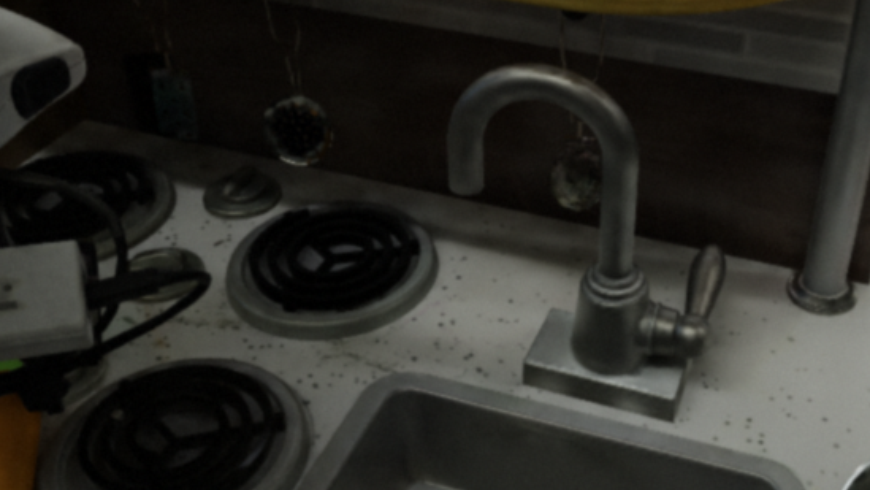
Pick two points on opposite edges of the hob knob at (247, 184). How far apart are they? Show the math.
Actual span ≈ 3.5 cm
Edges: (221, 201), (263, 175)
Apparent span = √((263 − 221)² + (201 − 175)²) = 49 px
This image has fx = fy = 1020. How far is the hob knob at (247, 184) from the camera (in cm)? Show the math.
Depth = focal length × actual span / apparent span = 1020 × 3.5 / 49 = 72.9 cm
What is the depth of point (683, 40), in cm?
58.5
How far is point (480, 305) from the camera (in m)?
0.65
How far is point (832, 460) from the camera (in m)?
0.55
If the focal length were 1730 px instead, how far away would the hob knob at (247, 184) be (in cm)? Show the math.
Depth = focal length × actual span / apparent span = 1730 × 3.5 / 49 = 123.6 cm
